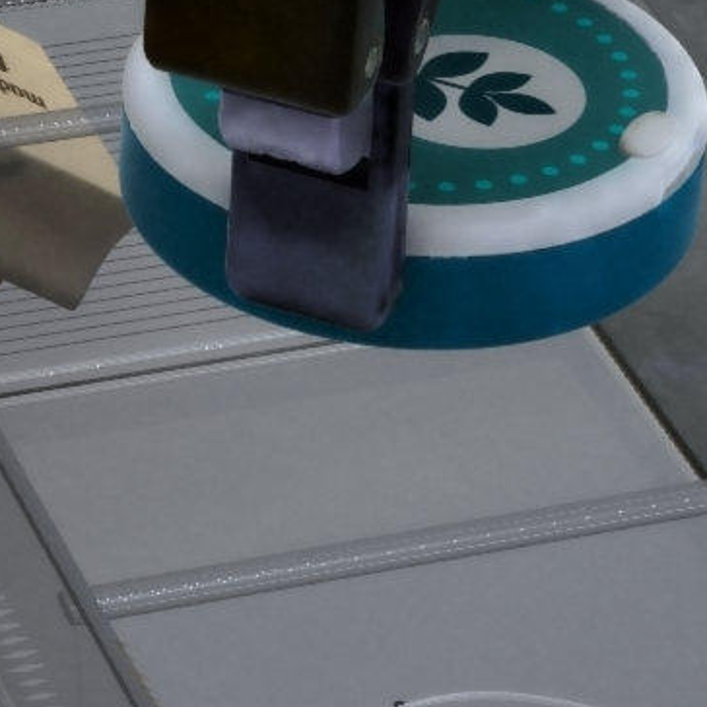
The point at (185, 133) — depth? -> The z-distance from the camera to the point at (185, 133) is 79.0cm.
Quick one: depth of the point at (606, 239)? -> The camera's distance to the point at (606, 239) comes out to 78.5cm.
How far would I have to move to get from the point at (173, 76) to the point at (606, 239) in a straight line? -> The point at (173, 76) and the point at (606, 239) sit about 6.3cm from each other.
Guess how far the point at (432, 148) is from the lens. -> The point at (432, 148) lies at roughly 79.1cm from the camera.
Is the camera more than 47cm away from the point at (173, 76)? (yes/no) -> yes
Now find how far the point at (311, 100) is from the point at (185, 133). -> Taking depth into account, the point at (185, 133) and the point at (311, 100) are 6.4cm apart.
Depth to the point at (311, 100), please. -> The camera sees the point at (311, 100) at a depth of 72.8cm.
